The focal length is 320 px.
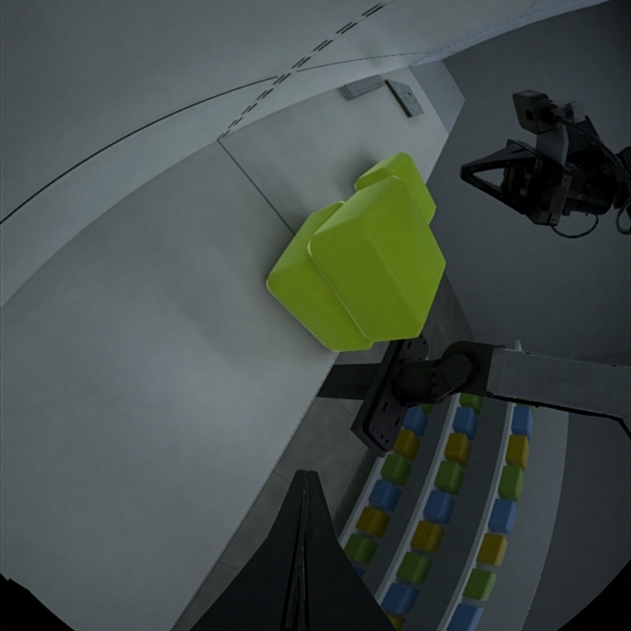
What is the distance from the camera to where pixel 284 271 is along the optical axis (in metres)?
0.294

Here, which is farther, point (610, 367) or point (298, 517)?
point (610, 367)

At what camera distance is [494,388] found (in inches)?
12.68

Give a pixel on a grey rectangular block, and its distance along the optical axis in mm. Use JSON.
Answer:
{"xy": [370, 81], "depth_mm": 537}

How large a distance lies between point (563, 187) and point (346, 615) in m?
0.349

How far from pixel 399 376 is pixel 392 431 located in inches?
3.06

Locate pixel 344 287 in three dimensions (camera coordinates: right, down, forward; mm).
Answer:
(25, -25, 277)

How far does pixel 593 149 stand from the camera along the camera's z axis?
247 mm

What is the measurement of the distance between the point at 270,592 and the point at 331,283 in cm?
25.4

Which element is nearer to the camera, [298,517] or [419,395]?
[298,517]

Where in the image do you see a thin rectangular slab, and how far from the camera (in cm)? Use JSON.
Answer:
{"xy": [404, 89], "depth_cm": 67.3}

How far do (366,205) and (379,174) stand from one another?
20.3cm

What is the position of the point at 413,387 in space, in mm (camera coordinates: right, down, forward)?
(129, 94, 403)

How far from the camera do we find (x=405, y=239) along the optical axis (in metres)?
0.272

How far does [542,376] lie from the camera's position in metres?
0.288

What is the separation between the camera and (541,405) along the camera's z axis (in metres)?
0.300

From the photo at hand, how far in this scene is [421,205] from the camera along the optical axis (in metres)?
0.465

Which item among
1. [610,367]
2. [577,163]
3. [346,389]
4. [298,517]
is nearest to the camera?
[298,517]

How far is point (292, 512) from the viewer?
0.247 feet
